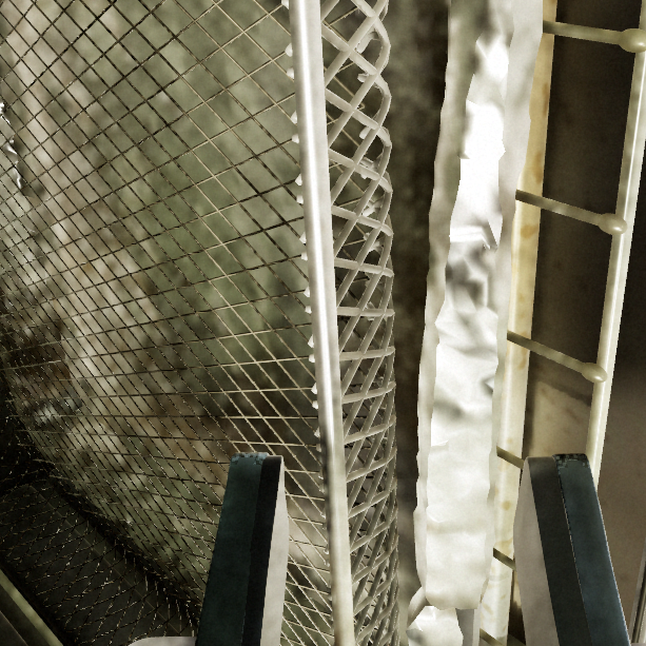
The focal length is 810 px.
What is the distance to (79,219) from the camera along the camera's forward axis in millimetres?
275

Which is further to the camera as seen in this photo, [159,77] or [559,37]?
[159,77]

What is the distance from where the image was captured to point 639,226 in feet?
0.608

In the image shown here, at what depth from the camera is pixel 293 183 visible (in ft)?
0.596

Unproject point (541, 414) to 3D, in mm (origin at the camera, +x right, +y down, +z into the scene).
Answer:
(64, 27, 235)

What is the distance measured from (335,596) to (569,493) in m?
0.038

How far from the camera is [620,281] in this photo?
0.455 feet

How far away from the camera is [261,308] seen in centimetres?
21.3

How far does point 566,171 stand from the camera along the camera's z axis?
0.194 metres

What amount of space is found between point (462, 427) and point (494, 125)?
0.051m

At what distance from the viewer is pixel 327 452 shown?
10.7 centimetres

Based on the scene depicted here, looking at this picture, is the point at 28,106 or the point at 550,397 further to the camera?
the point at 28,106

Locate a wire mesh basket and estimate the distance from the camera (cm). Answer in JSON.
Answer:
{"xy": [318, 193], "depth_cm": 8.8}

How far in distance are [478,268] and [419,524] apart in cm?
5.6

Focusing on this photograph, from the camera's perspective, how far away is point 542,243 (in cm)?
20.9

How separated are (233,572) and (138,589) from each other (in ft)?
0.771

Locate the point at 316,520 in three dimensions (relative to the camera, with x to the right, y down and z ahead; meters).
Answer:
(-0.001, 0.056, 0.237)

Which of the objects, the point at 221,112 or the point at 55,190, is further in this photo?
the point at 55,190
